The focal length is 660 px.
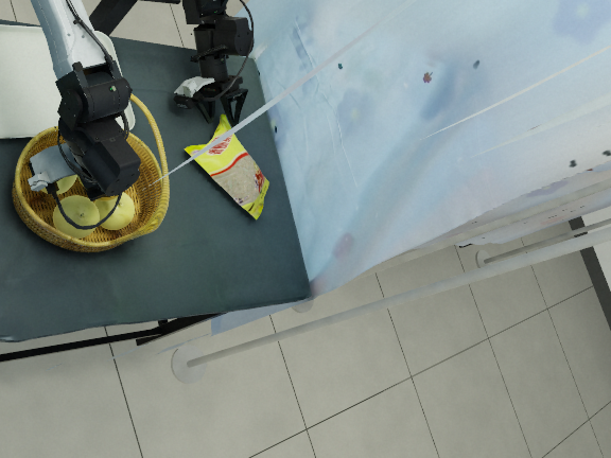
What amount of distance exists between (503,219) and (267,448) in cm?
105.8

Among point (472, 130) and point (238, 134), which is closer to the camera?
point (472, 130)

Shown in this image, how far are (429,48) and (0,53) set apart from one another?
0.77 m

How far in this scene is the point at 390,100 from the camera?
1.29 metres

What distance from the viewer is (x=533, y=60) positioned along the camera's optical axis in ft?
3.47

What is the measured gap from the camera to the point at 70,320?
1127mm

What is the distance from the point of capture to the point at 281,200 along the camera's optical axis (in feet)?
5.00

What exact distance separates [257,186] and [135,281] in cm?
35.4

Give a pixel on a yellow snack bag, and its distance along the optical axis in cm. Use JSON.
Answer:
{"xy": [245, 190], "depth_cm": 140.8}

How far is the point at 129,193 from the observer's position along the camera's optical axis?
1.27 m

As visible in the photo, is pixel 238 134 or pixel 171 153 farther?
pixel 238 134

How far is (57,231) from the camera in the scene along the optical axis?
1.07 m

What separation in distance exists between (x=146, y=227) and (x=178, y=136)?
388 mm

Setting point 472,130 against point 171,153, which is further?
point 171,153

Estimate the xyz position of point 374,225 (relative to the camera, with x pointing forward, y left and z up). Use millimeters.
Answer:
(1340, -140, 8)

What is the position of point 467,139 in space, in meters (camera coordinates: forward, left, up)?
(1.138, -0.277, 0.153)

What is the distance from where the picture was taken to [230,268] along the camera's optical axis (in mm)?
1374

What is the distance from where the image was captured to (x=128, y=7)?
1.48 m
